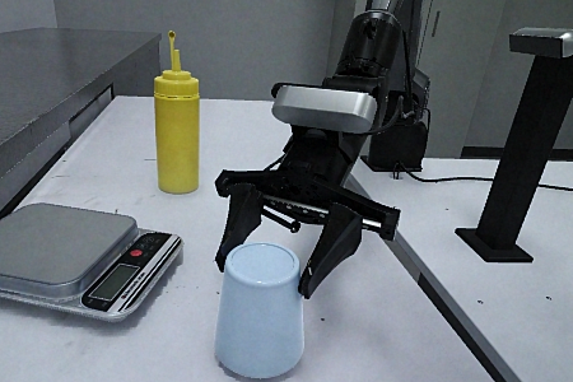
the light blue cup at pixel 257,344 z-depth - 0.295m
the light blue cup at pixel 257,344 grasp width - 0.064m
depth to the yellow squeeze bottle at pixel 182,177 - 0.601m
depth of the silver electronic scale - 0.376m
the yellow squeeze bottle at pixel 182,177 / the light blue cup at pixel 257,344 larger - The yellow squeeze bottle
